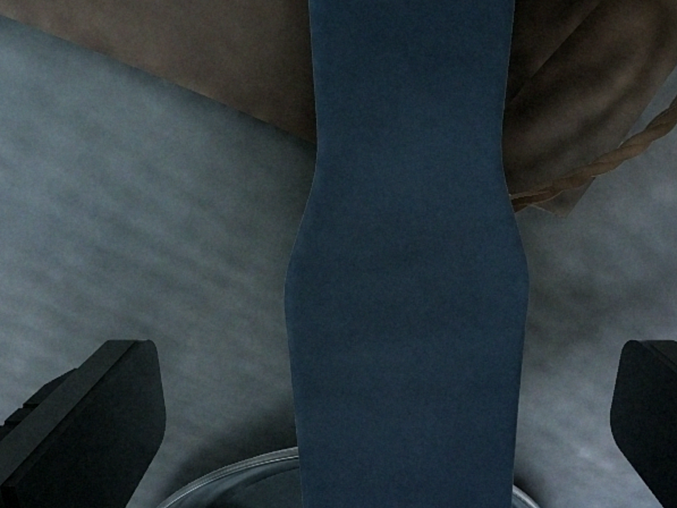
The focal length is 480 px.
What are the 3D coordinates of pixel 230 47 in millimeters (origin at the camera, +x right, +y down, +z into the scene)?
(-18, -34, 80)

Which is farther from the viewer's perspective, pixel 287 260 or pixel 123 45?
pixel 287 260

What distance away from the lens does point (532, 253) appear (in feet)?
0.349

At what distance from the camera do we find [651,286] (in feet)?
0.364

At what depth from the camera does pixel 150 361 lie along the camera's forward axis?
87 mm

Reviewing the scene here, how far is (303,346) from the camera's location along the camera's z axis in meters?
0.076

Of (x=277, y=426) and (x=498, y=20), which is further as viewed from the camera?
(x=277, y=426)

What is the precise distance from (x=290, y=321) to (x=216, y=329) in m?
0.049

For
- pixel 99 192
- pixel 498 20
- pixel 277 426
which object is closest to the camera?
pixel 498 20

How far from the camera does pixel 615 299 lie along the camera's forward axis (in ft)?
0.370

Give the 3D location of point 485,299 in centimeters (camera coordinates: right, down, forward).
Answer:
(2.3, 0.7, 7.3)

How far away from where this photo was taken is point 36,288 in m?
0.111

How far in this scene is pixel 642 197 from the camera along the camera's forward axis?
0.327 ft

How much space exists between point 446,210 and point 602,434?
0.110 m

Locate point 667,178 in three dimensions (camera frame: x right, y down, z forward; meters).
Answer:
(0.068, -0.016, 0.097)

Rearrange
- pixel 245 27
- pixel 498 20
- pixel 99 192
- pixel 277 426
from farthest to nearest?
pixel 277 426
pixel 99 192
pixel 245 27
pixel 498 20

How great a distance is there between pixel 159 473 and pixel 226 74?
0.390ft

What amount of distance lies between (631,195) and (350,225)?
6.8 cm

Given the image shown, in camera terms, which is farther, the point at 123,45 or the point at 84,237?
the point at 84,237

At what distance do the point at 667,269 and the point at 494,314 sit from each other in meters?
0.063

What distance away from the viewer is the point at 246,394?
0.128m

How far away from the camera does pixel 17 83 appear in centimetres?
8.9

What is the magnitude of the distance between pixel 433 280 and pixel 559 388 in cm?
7.9
